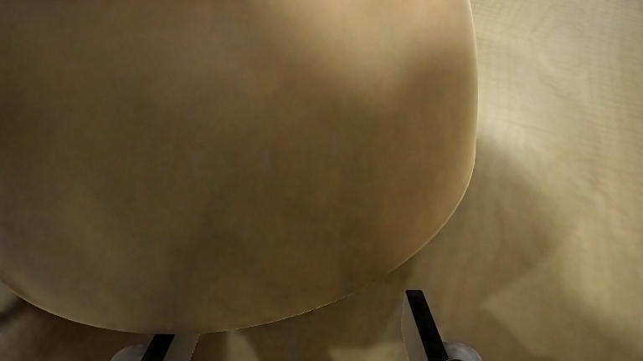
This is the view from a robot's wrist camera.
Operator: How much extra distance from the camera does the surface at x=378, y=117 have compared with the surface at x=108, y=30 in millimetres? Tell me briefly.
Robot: 23 mm farther.
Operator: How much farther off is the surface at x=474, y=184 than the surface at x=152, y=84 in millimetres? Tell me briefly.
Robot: Estimated 142 mm.
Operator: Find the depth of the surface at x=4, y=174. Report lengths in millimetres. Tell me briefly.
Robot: Looks like 102 mm.
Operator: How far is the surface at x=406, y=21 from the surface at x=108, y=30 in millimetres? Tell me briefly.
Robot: Just about 80 mm.
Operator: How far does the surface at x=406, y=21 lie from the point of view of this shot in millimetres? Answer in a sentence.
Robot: Its depth is about 111 mm.
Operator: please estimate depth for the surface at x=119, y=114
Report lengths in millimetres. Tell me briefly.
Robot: Estimated at 91 mm.
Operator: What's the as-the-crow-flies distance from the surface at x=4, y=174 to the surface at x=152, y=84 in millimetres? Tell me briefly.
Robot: ~52 mm
